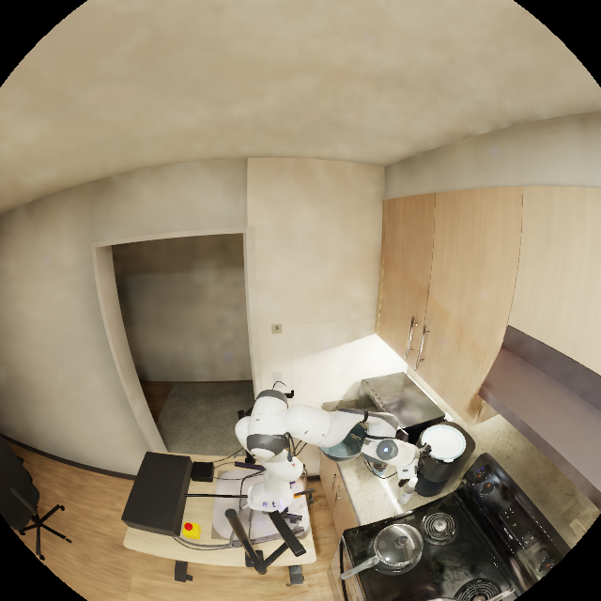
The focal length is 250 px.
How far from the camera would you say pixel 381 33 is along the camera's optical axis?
231mm

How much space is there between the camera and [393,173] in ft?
3.65

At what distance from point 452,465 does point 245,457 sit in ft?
3.60

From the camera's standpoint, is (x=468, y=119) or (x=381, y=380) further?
(x=381, y=380)

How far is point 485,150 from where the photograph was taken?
1.762 feet

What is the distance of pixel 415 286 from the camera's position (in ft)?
3.37

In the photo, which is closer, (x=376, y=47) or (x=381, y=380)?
(x=376, y=47)

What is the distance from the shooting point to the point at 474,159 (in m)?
0.59

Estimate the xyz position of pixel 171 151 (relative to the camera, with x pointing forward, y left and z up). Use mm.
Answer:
(832, 535, 617)

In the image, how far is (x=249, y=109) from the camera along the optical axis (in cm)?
55.9

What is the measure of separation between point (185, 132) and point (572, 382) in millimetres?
1311

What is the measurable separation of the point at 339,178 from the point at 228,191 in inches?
21.94

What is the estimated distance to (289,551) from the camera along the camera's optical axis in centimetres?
71.1

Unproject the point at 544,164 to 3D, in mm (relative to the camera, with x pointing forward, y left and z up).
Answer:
(354, -606, 337)

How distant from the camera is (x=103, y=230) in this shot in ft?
3.41

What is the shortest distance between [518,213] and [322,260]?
3.107 feet

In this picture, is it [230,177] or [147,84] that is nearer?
[147,84]
